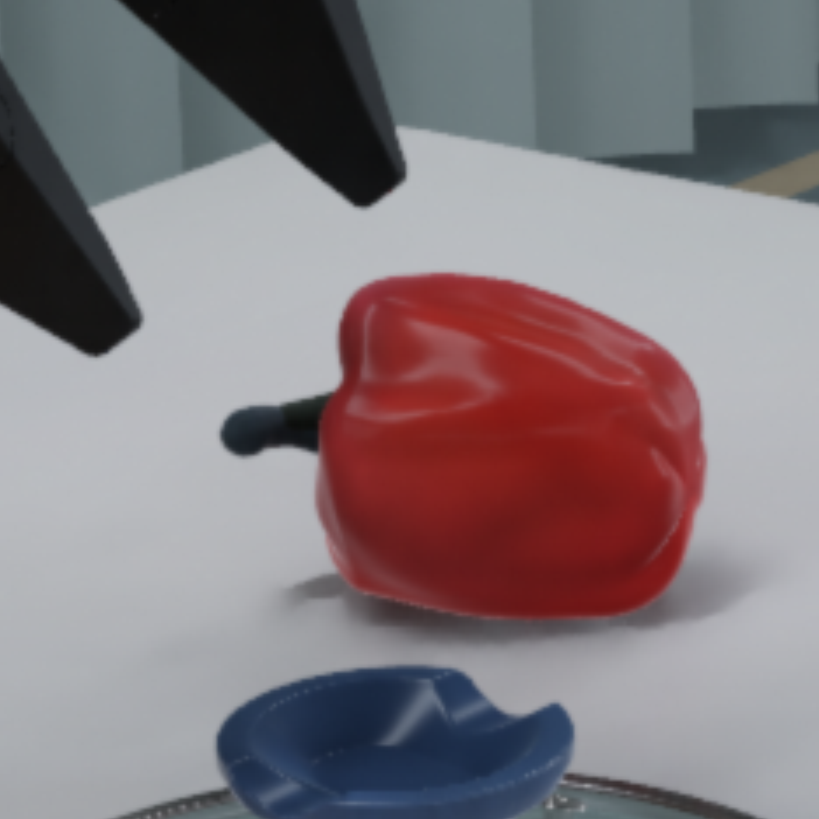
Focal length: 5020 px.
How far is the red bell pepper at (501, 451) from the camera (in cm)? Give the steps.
Actual span ≈ 8.8 cm
Edges: (291, 402), (702, 499)
Span in the image = √((702 - 291)² + (499 - 402)²) = 422 px
Distance from the camera = focal length × actual span / span in the image = 5020 × 8.8 / 422 = 104.7 cm
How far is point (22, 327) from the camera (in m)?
1.236
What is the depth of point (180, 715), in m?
0.997
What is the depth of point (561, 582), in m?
1.027
